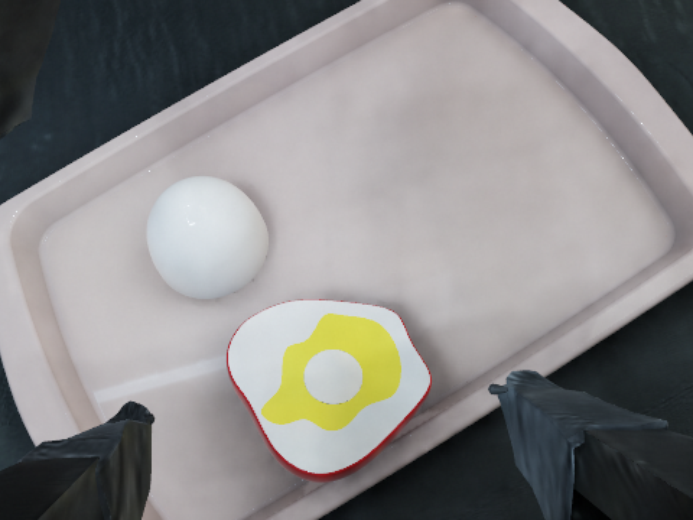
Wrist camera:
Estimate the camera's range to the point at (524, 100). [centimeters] around 30.0 cm
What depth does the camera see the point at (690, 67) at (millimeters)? around 301 mm
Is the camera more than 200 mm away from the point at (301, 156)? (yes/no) yes
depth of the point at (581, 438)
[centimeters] around 12.1 cm
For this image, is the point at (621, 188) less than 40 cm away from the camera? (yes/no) yes
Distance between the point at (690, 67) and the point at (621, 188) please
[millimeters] around 56 mm
